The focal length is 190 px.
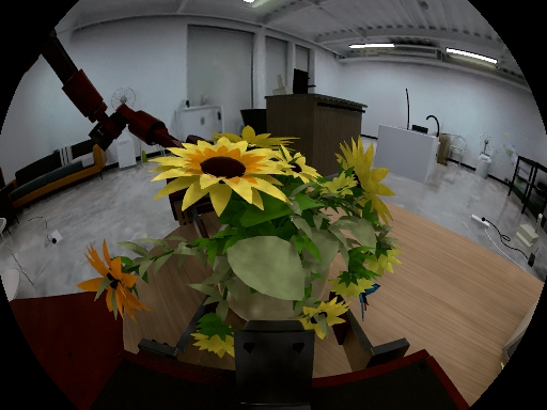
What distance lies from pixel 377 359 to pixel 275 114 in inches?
58.85

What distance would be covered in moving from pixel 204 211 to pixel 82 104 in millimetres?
470

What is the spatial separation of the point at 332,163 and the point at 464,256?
4.204 feet

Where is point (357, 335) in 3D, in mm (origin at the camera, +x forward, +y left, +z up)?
(90, -50, -78)

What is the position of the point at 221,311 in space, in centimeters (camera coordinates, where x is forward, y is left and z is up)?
(9.1, 2.8, -5.7)

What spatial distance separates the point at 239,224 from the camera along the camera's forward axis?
116mm

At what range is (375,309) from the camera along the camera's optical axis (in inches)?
6.57

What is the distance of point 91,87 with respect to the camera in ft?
0.893

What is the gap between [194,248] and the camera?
0.338 ft

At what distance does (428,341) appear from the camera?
0.116m

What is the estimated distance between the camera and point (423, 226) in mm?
298

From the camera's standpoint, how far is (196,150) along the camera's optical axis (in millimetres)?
129

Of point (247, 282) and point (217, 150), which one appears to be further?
point (217, 150)

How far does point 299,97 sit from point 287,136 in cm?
29.7

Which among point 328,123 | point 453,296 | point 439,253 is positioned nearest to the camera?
point 453,296

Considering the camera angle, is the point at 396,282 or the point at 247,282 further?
the point at 396,282

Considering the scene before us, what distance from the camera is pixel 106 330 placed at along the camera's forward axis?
0.213 meters
